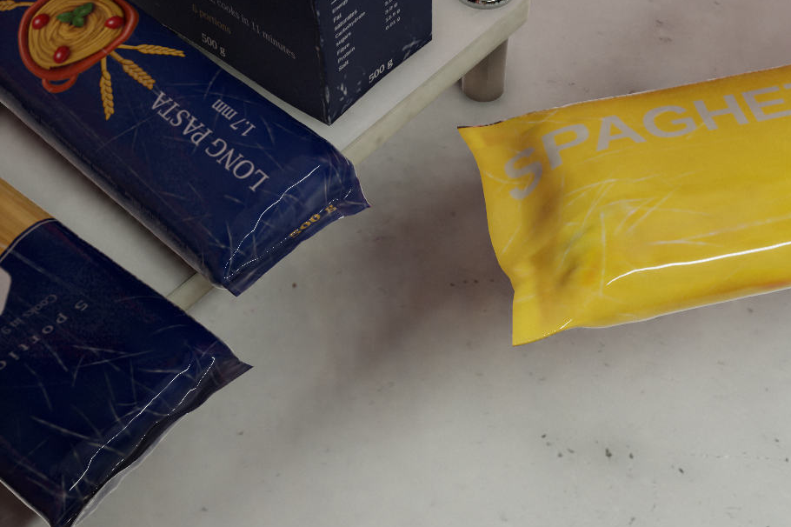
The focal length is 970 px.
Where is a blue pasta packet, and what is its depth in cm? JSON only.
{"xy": [157, 110], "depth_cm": 37.3}
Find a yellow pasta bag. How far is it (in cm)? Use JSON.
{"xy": [616, 183], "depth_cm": 29.9}
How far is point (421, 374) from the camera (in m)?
0.43
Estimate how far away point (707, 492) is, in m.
0.40
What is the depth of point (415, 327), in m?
0.44
